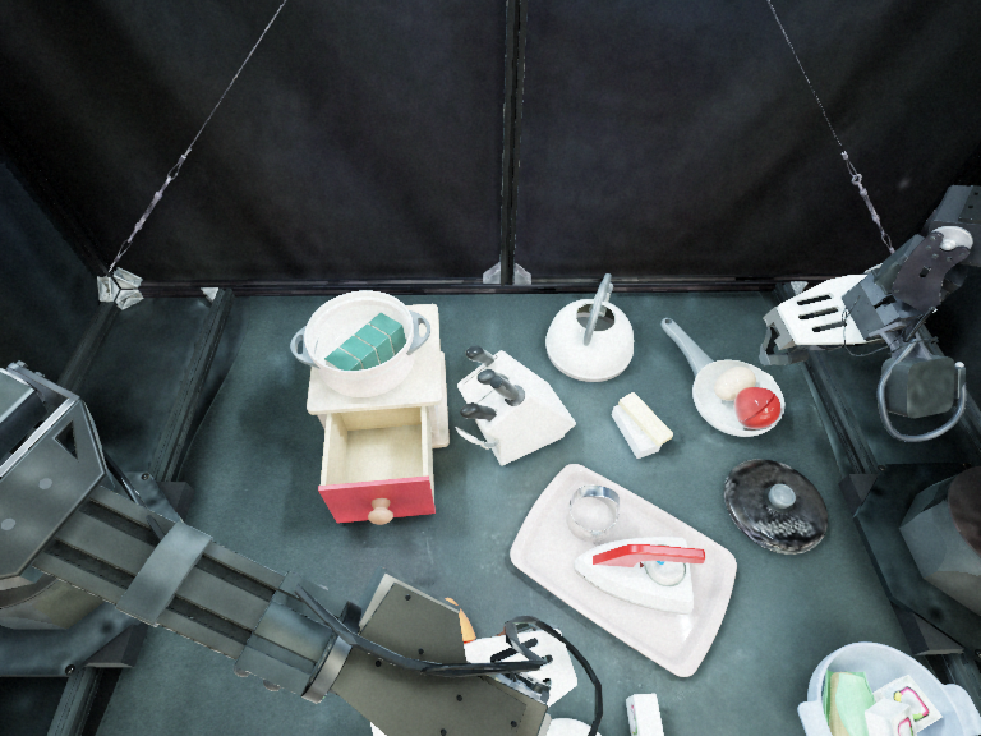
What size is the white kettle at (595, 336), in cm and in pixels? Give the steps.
True size ≈ 11.8 cm
Edge pixels: (556, 369), (624, 314)
Size in the image = sqrt((624 - 556)^2 + (369 - 314)^2) = 87 px
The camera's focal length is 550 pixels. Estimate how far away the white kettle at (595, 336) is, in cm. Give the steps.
Distance from the camera = focal length * true size / size in the image = 550 * 11.8 / 87 = 74.6 cm
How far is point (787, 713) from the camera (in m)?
0.528
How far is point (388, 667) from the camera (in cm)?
26.7
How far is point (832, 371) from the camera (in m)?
0.751
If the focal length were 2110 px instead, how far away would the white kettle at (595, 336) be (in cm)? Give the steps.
Distance from the camera = focal length * true size / size in the image = 2110 * 11.8 / 87 = 286.2 cm
